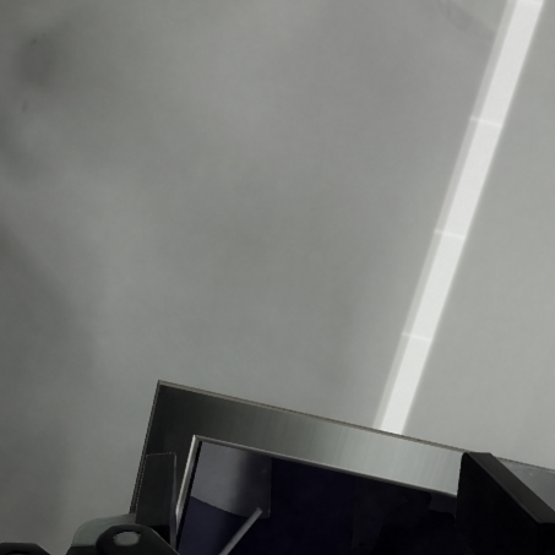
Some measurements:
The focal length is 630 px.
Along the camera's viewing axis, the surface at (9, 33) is 19.4 centimeters out.
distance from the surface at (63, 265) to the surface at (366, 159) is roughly 10.6 centimeters
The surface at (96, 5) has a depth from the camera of 19.6 centimeters.
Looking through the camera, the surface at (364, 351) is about 22.0 centimeters away.
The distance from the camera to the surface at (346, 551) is 62.9 centimeters.
